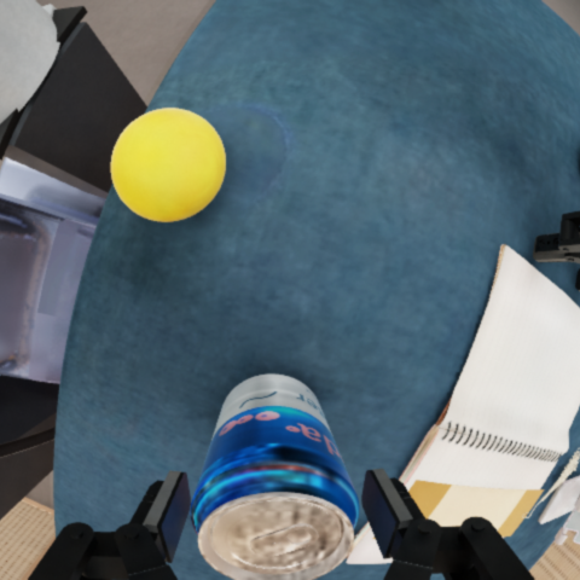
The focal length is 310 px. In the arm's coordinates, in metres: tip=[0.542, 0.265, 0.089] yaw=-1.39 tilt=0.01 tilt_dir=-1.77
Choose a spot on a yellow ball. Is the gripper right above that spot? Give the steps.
Yellow ball: pixel (156, 186)
Going straight down, the gripper lands at: (273, 421)
Offset right in the image: about -0.056 m
Offset up in the image: about 0.134 m
Image right, in the arm's axes = (cos(yaw), sin(yaw)) = (cos(-1.39), sin(-1.39)) = (0.180, -0.984)
Image up, in the arm's axes = (-sin(yaw), cos(yaw)) = (0.984, 0.180)
Move = offset right * image right + offset up * image up = -0.056 * (0.180, -0.984) + 0.134 * (0.984, 0.180) = (0.122, 0.079) m
Target = tip + move = (0.542, 0.265) + (0.122, 0.079) = (0.664, 0.344) m
Length of the move = sqrt(0.122^2 + 0.079^2) = 0.145 m
Lined up (within 0.02 m)? 0.145 >= 0.02, so no
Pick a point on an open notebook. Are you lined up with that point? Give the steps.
Open notebook: pixel (518, 434)
Going straight down, the gripper lands at: (273, 421)
Offset right in the image: about 0.216 m
Offset up in the image: about -0.041 m
Image right, in the arm's axes = (cos(yaw), sin(yaw)) = (cos(-1.39), sin(-1.39)) = (0.180, -0.984)
Image up, in the arm's axes = (-sin(yaw), cos(yaw)) = (0.984, 0.180)
Move = offset right * image right + offset up * image up = 0.216 * (0.180, -0.984) + (-0.041) * (0.984, 0.180) = (-0.001, -0.220) m
Target = tip + move = (0.542, 0.265) + (-0.001, -0.220) = (0.541, 0.045) m
Length of the move = sqrt((-0.001)^2 + (-0.220)^2) = 0.220 m
Lined up (within 0.02 m)? 0.220 >= 0.02, so no
